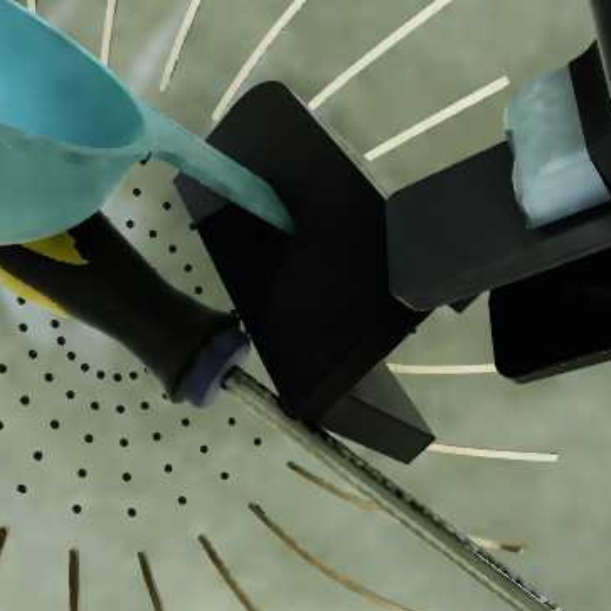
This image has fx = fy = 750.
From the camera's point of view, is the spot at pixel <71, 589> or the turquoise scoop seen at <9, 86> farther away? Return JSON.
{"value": "spot at pixel <71, 589>"}
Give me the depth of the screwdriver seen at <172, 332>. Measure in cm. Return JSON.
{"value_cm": 15.6}
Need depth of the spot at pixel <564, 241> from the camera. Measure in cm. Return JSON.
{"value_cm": 10.8}
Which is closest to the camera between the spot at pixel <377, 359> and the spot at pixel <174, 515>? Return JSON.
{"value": "spot at pixel <377, 359>"}
